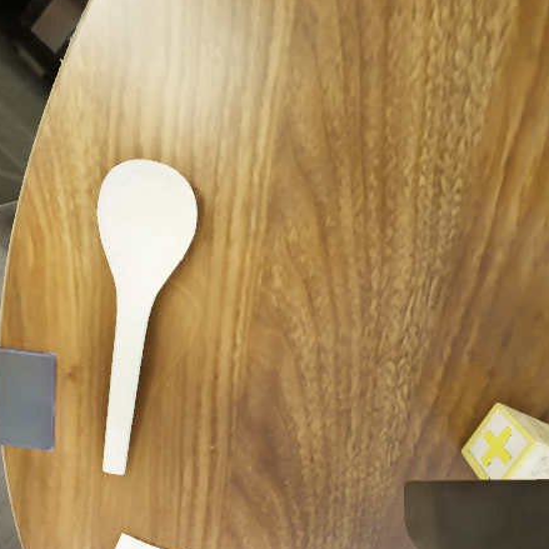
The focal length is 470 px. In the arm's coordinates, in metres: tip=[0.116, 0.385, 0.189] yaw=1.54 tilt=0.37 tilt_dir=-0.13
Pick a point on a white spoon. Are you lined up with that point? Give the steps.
White spoon: pixel (161, 221)
Spot straight below the gripper: (214, 316)
Offset right in the picture: about -0.021 m
Offset up in the picture: about 0.040 m
Picture right, in the arm's axes = (cos(yaw), sin(yaw)) = (cos(1.54), sin(1.54)) = (0.031, 1.000)
Picture up, in the arm's axes = (-sin(yaw), cos(yaw)) = (-1.000, 0.031)
Move = offset right * picture right + offset up * picture up = -0.021 * (0.031, 1.000) + 0.040 * (-1.000, 0.031) = (-0.041, -0.020) m
New position = tip + move = (0.116, 0.385) + (-0.041, -0.020) = (0.075, 0.365) m
Distance to move = sqrt((-0.041)^2 + (-0.020)^2) = 0.046 m
Lined up (within 0.02 m)? 0.046 >= 0.02, so no
